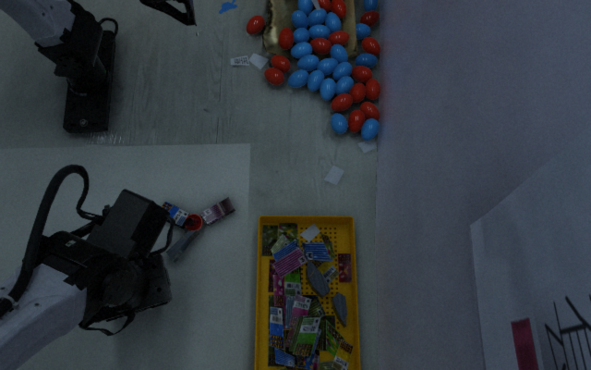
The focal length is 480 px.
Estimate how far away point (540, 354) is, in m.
0.29
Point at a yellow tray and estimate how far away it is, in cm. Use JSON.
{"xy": [345, 227], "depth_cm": 76.8}
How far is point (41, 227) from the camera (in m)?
0.44
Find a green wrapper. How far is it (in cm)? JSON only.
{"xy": [305, 332], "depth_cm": 69.8}
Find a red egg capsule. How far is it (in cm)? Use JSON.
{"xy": [338, 35], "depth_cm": 86.9}
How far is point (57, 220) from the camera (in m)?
0.77
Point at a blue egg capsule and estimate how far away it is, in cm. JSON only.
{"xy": [325, 67], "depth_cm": 85.5}
